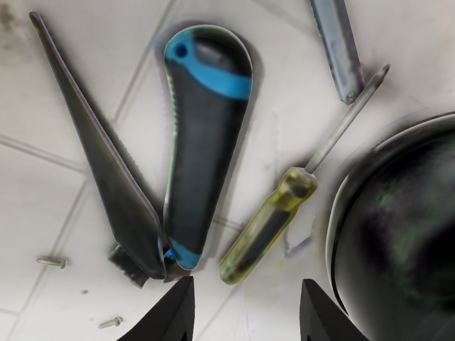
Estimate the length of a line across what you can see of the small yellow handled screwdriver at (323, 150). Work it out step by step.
Physical span ≈ 15.7 cm
Endpoints: (224, 282), (389, 63)
Span in pixels = √((389 - 224)² + (282 - 63)²) = 274 px
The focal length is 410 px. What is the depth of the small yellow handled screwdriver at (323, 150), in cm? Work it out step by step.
Depth = focal length × physical span / span in pixels = 410 × 15.7 / 274 = 23.5 cm
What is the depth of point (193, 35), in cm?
17.6
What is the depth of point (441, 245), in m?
0.179
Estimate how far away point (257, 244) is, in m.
0.240
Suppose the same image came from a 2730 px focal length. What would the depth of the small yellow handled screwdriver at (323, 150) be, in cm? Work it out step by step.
Depth = focal length × physical span / span in pixels = 2730 × 15.7 / 274 = 156.4 cm
